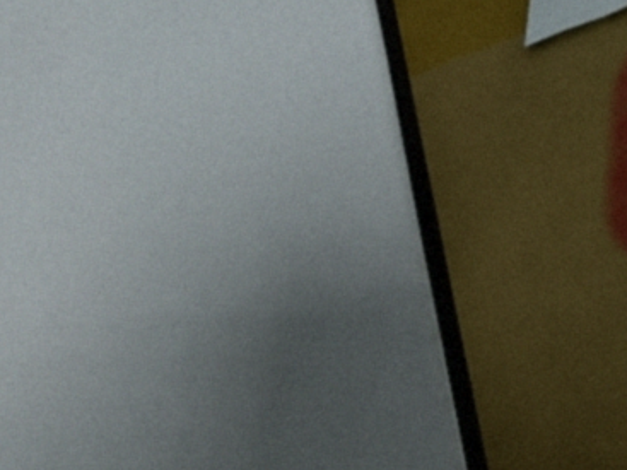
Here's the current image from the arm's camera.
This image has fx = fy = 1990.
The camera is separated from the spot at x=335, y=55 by 9.8 cm.
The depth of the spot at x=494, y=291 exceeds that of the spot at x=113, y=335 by 19.1 cm.
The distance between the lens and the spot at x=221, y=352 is 8.4 cm.
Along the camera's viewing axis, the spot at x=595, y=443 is 25.2 cm out.
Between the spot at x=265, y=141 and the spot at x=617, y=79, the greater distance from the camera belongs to the spot at x=617, y=79.
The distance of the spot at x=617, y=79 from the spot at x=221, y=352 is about 20.0 cm.
